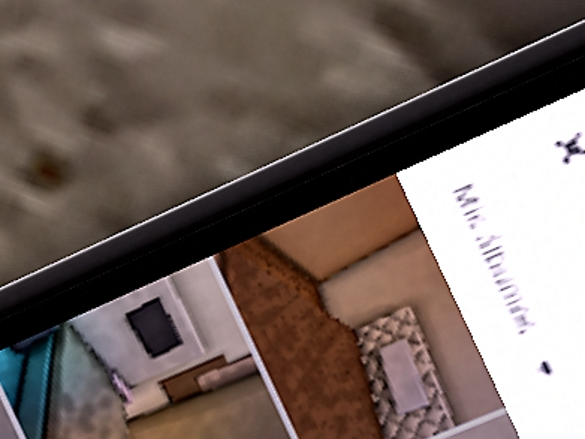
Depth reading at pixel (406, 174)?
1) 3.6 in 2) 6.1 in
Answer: 2) 6.1 in
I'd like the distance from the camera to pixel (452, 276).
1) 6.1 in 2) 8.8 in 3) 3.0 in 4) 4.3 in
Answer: 1) 6.1 in
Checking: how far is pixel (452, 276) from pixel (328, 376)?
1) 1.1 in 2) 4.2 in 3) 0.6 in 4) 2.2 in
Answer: 3) 0.6 in
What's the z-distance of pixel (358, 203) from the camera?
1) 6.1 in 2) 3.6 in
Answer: 1) 6.1 in
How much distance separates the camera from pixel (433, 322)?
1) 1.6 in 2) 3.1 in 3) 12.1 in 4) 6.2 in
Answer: 4) 6.2 in
